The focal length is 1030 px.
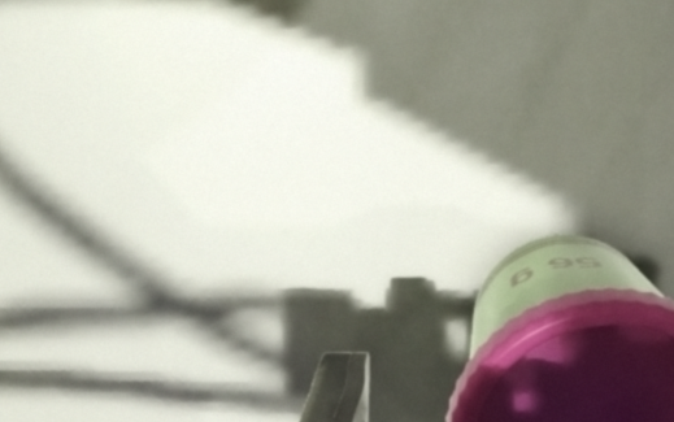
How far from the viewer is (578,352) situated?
160 millimetres

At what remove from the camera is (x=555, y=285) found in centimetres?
17.2

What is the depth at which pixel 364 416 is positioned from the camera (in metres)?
0.143

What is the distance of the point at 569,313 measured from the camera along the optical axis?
0.494 feet

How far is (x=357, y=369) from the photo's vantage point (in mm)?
150
